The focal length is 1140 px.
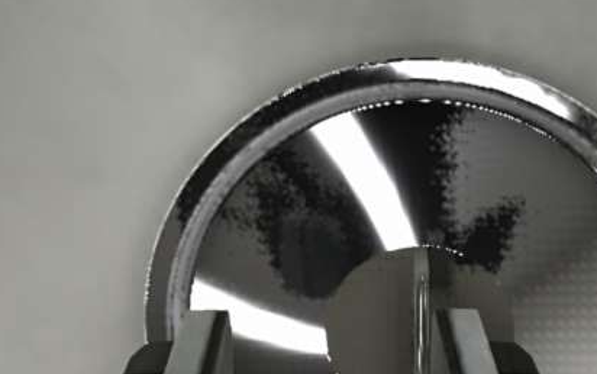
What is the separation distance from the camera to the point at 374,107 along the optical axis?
7.73 inches

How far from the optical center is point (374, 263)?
200 millimetres

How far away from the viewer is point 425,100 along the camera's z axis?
195 millimetres

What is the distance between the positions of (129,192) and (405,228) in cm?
5.0

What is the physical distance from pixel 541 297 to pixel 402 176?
3.3cm

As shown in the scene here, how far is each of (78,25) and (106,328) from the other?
0.185 feet

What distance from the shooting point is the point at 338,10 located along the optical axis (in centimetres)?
19.3

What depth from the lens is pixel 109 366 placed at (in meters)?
0.22

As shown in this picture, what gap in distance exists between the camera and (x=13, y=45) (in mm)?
199

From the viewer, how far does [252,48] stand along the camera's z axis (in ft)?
0.64

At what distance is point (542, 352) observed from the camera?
204 millimetres

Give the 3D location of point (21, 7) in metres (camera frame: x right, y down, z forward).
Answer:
(-0.048, -0.031, 0.197)

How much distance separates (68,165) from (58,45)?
22mm

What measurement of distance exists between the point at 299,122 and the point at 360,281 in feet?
0.10

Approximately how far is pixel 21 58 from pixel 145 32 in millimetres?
22

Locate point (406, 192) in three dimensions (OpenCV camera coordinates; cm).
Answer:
(1.9, 0.1, 19.8)

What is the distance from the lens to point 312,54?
0.642 feet

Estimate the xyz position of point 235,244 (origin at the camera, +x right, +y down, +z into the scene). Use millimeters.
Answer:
(-11, 10, 205)
